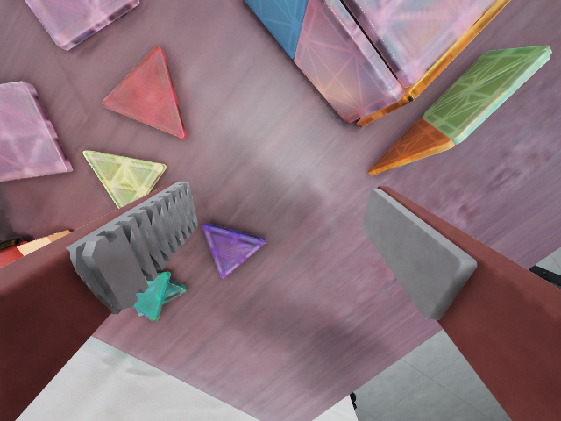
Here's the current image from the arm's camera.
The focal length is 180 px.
### Is point (556, 7) left or right of the robot hand? Reply in plain English.
Looks like right.

### Across and up/down, how far is the red triangle tile at (136, 91) from where the TCP is pointing? Reply in plain English.
5.0 inches left and 2.1 inches up should do it.

### How far must the end effector travel sideways and vertically to aim directly at the purple triangle tile at (221, 241)? Reply in plain English.
Needs 2.7 inches left and 3.5 inches down to point at the purple triangle tile at (221, 241).

### Give the along-axis distance from the fingertip plane to the yellow triangle tile at (145, 174). Reply in plain English.
Roughly 4.0 inches.

### Could you tell me how far to the left or right the yellow triangle tile at (145, 174) is from the fingers? Reply in plain English.
Approximately 5.3 inches left.

### Tell me the sideways offset of point (331, 119) relative to the end effector. Reply in plain English.
Maybe 1.9 inches right.

### What's the along-axis gap between the gripper tips and the purple triangle tile at (221, 241)? Reply in plain English.
Approximately 3.7 inches.

